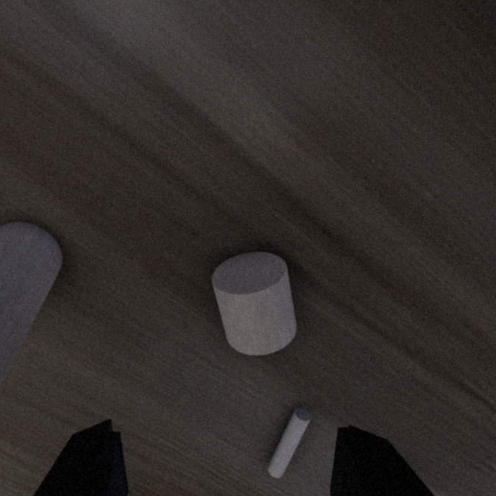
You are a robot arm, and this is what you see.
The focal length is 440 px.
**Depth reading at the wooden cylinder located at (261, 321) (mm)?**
164 mm

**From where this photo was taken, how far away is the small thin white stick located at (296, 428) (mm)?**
225 mm

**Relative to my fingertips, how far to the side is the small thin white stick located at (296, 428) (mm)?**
right by 39 mm

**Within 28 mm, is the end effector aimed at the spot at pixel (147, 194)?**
no

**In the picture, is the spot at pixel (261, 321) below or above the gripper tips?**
above

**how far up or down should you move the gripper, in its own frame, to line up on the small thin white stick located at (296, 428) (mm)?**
down by 78 mm

